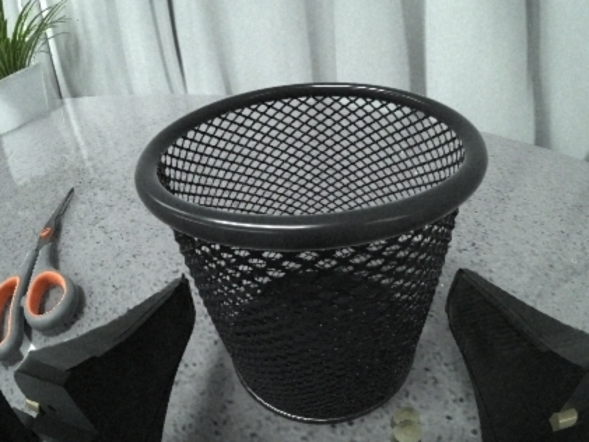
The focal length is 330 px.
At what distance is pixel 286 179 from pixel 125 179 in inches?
8.79

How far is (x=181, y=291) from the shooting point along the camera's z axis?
118mm

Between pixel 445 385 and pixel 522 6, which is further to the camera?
pixel 522 6

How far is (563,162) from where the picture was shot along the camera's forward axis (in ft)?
0.839

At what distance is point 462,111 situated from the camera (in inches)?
14.22

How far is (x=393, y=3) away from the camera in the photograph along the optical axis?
31.2cm

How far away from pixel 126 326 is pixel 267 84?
0.476 metres

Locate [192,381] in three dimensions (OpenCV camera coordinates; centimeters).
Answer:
(-4.5, 6.9, 12.9)

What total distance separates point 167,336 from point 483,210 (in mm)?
208

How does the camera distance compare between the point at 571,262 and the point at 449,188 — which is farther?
the point at 571,262

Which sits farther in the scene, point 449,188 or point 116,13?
point 116,13

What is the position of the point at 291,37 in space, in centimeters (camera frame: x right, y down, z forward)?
(-0.6, -25.2, 40.9)

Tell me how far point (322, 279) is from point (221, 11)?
470mm

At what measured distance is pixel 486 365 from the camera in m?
0.082

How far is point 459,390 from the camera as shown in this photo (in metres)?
0.112

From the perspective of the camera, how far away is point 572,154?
0.977 ft

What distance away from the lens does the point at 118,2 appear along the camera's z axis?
597mm
